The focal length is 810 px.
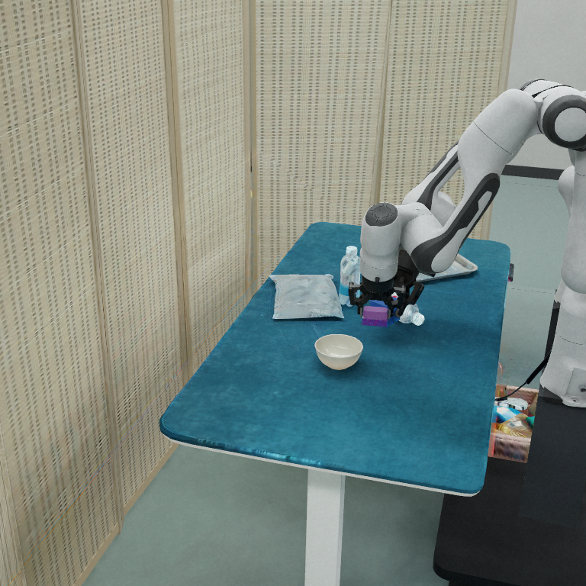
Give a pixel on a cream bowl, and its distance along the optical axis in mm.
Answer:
(331,355), 2044 mm

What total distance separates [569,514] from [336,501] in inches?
23.52

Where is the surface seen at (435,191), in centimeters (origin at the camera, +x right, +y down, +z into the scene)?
(35.0, -24.9, 200.2)

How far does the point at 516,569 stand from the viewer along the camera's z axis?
2229 millimetres

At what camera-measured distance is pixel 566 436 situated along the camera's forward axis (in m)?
1.926

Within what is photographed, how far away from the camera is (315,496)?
189.6 cm

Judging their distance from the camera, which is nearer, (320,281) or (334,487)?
(334,487)

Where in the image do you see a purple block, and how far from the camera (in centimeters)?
[378, 314], 199.8 centimeters

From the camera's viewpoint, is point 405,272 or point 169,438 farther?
point 405,272

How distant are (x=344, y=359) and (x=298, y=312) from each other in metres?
0.325

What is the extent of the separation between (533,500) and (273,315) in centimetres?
82.5

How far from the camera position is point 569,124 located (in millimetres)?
1598

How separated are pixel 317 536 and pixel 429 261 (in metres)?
0.719

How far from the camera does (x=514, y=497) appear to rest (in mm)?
2506

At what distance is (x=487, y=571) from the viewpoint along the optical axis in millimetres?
2222

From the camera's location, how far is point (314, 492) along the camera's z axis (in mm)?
1892

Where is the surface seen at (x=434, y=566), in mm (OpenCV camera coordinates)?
(394, 761, 2260)

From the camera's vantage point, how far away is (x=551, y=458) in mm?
1963

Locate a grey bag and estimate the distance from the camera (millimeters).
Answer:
(304,288), 2364 millimeters

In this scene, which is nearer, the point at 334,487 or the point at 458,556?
the point at 334,487
